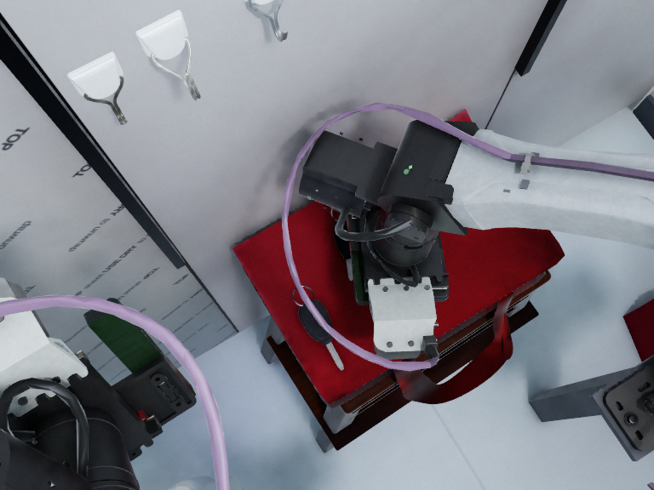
range to the white wall hook @ (164, 38)	44.2 centimeters
the point at (603, 210) or the point at (410, 292) farther away	the point at (410, 292)
depth of the point at (500, 290)	85.2 centimeters
the point at (2, 425) depth	37.9 centimeters
the point at (467, 218) z distance from camera	55.7 centimeters
depth at the point at (354, 260)	75.2 centimeters
the point at (393, 407) camera range	114.1 centimeters
